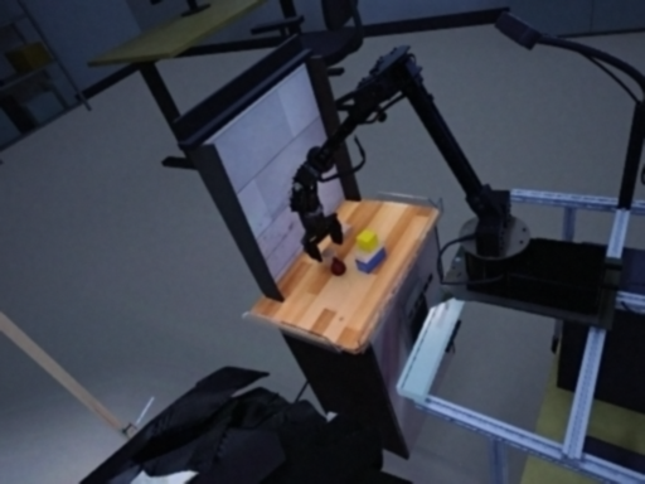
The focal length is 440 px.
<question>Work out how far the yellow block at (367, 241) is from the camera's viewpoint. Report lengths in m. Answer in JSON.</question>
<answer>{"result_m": 0.842}</answer>
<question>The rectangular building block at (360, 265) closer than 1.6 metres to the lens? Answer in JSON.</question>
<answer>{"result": true}</answer>
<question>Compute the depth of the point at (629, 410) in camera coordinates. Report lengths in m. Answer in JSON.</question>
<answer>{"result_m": 0.905}</answer>
